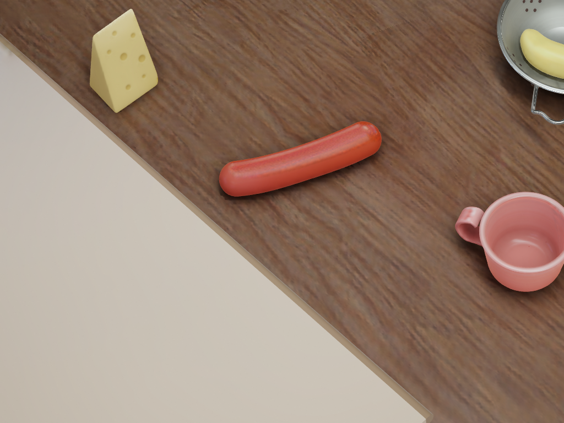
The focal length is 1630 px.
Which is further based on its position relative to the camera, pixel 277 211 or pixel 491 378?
pixel 277 211

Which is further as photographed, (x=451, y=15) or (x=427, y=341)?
(x=451, y=15)

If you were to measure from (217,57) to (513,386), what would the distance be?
1.100ft

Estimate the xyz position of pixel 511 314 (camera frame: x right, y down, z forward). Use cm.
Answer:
(15.0, 6.8, 106.9)

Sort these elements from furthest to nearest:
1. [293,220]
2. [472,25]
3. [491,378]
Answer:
1. [472,25]
2. [293,220]
3. [491,378]

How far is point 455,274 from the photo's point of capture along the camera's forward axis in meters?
1.09

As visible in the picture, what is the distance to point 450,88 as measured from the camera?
1.17 metres

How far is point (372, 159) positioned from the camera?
1.14 m

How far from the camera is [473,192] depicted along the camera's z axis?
1119 mm

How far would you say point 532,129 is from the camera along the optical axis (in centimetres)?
114.1

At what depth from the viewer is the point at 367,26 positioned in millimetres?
1200

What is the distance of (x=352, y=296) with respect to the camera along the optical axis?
108.6 centimetres

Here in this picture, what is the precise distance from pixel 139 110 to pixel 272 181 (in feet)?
0.41

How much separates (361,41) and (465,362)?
0.27 metres

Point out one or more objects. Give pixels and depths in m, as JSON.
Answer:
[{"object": "yellow banana", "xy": [543, 53], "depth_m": 1.141}, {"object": "pink cup", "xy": [518, 224], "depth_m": 1.088}, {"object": "red sausage", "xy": [278, 175], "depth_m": 1.115}, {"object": "yellow cheese wedge", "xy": [126, 60], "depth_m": 1.164}]

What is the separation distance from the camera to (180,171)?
1.15 meters

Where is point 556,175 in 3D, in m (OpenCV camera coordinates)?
(0.188, -0.024, 1.120)

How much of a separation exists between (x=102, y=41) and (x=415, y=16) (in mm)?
232
